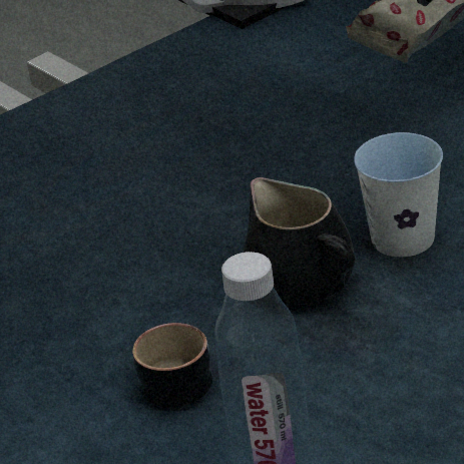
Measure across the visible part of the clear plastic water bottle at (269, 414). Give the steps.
Actual size ≈ 5.3 cm
Edges: (226, 420), (306, 409)
Size in the image = √((306 − 226)² + (420 − 409)²) = 81 px
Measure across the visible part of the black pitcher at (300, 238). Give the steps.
Actual size ≈ 9.7 cm
Edges: (293, 304), (307, 186)
Size in the image = √((307 − 293)² + (304 − 186)²) = 119 px
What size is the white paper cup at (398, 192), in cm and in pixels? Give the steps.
Actual size ≈ 10.2 cm
Edges: (398, 132), (398, 256)
Size in the image = 256 − 132 = 124 px
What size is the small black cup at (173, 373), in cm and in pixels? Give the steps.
Actual size ≈ 6.7 cm
Edges: (166, 323), (178, 406)
Size in the image = √((178 − 166)² + (406 − 323)²) = 84 px
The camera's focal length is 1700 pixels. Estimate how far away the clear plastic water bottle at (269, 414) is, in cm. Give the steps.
Distance from the camera = focal length × actual size / size in the image = 1700 × 5.3 / 81 = 111.2 cm
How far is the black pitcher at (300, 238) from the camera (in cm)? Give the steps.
Distance from the camera = focal length × actual size / size in the image = 1700 × 9.7 / 119 = 138.6 cm
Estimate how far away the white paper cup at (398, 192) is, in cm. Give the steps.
Distance from the camera = focal length × actual size / size in the image = 1700 × 10.2 / 124 = 139.8 cm
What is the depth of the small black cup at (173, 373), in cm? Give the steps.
Distance from the camera = focal length × actual size / size in the image = 1700 × 6.7 / 84 = 135.6 cm
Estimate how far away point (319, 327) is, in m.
1.344
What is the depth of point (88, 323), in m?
1.373
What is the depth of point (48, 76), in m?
1.773
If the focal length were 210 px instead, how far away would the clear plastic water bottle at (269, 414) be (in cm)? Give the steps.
Distance from the camera = focal length × actual size / size in the image = 210 × 5.3 / 81 = 13.7 cm
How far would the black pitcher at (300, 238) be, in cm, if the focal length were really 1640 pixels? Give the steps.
Distance from the camera = focal length × actual size / size in the image = 1640 × 9.7 / 119 = 133.7 cm
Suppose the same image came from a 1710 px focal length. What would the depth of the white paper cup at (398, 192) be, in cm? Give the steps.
Distance from the camera = focal length × actual size / size in the image = 1710 × 10.2 / 124 = 140.7 cm
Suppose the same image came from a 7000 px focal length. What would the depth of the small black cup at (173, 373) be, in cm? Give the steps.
Distance from the camera = focal length × actual size / size in the image = 7000 × 6.7 / 84 = 558.3 cm
